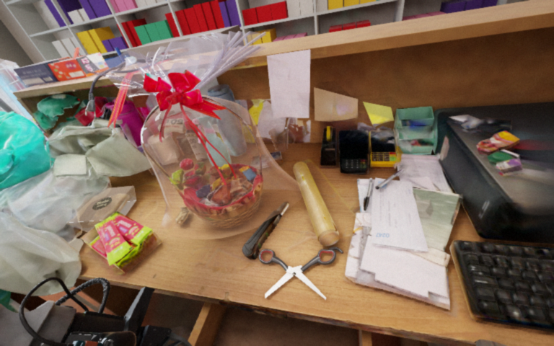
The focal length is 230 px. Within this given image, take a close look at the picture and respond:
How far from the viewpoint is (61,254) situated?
20.45 inches

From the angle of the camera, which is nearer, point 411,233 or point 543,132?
point 411,233

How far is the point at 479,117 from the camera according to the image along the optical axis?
0.565 meters

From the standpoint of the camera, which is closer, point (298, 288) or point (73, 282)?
point (298, 288)

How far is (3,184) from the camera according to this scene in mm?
558

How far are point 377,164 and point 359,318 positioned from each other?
1.286 ft

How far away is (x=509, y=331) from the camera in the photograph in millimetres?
321

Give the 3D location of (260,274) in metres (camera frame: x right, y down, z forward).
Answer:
(-0.032, 0.202, 0.452)

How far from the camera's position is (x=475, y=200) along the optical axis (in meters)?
0.436

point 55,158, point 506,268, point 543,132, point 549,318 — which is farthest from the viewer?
point 55,158

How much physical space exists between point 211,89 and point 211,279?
1.761 feet

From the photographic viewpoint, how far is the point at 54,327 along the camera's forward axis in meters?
0.229

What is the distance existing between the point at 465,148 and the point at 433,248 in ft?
0.760

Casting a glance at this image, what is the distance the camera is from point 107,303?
1036mm

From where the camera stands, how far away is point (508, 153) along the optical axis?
0.423 metres

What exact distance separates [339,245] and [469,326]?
0.719 ft

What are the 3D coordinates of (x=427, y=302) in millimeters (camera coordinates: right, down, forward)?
(239, 205, 360)

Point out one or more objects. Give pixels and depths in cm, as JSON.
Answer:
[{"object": "grey green bag", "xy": [112, 157], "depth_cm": 67.6}, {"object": "black keyboard", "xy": [496, 275], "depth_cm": 35.7}, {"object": "candy basket", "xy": [189, 126], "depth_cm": 41.1}]
